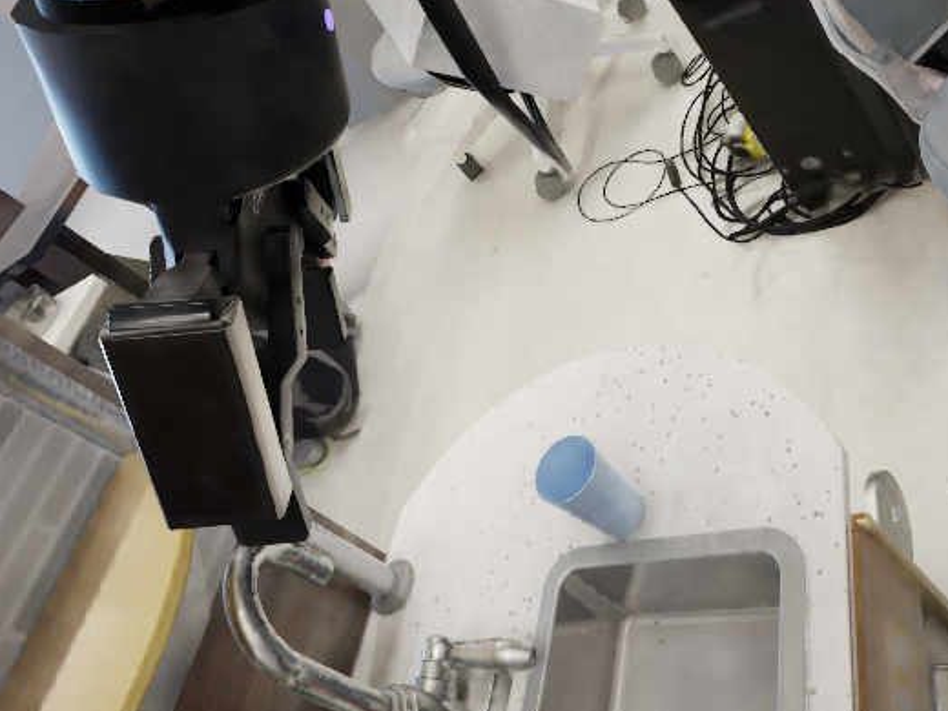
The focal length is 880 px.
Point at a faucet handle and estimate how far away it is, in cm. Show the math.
Position in the image: (442, 653)
Edges: (421, 660), (535, 663)
Size in the image = sqrt((535 - 421)^2 + (663 - 660)^2) = 114 px
Physical size ≈ 7.3 cm
Depth = focal length * physical size / size in the image = 880 * 7.3 / 114 = 56.4 cm
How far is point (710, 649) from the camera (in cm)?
56.7
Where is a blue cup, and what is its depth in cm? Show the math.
Position in the image: (613, 502)
Edges: (546, 450), (630, 534)
Size in the image = sqrt((630 - 546)^2 + (534 - 450)^2) = 119 px
Physical size ≈ 7.7 cm
Depth = focal length * physical size / size in the image = 880 * 7.7 / 119 = 56.9 cm
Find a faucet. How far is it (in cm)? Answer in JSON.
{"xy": [292, 555], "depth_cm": 53.6}
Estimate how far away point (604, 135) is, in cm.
201.2
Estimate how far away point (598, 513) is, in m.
0.55
